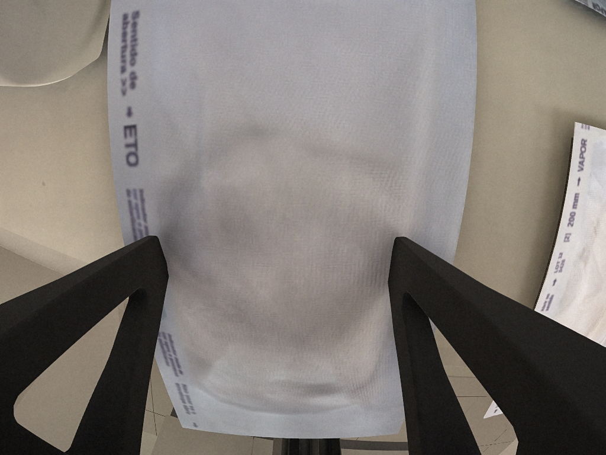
camera range to the point at (119, 411) ... 56 mm
estimated depth of the point at (330, 406) ... 109 mm
estimated depth of the point at (250, 2) ... 63 mm
the point at (237, 10) distance from viewpoint ... 64 mm
